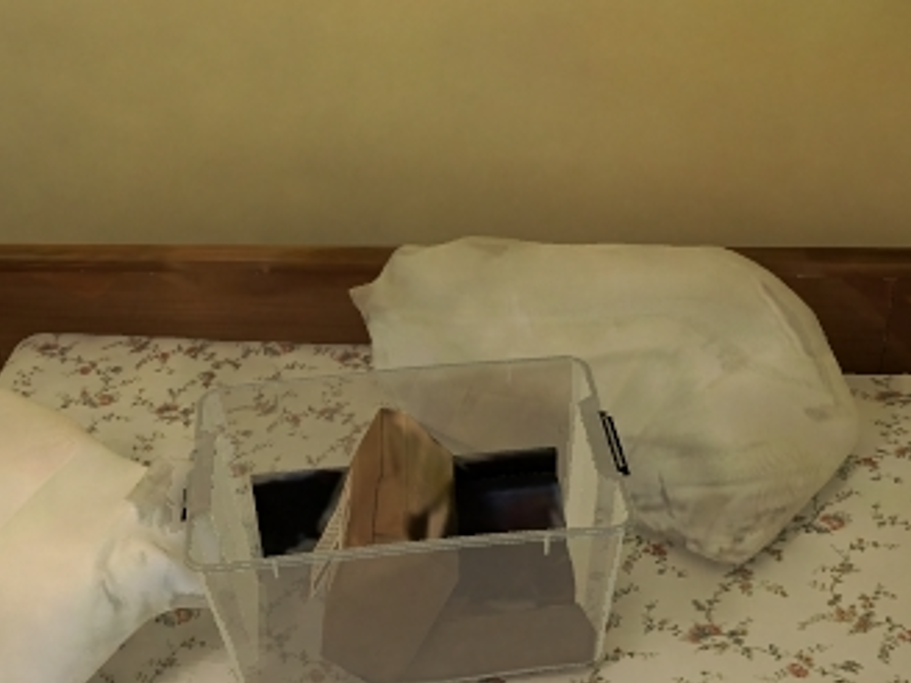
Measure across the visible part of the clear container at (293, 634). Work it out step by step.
Real span ≈ 54.5 cm
Edges: (183, 550), (633, 505)
Span in the image = √((633 − 183)² + (550 − 505)²) = 452 px
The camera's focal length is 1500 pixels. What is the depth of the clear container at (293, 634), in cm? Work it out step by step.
Distance from the camera = focal length × real span / span in the image = 1500 × 54.5 / 452 = 180.9 cm
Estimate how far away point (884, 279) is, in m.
2.39
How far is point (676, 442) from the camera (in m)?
2.12
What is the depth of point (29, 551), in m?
1.91
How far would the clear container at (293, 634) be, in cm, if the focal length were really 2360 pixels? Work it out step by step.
Distance from the camera = focal length × real span / span in the image = 2360 × 54.5 / 452 = 284.6 cm
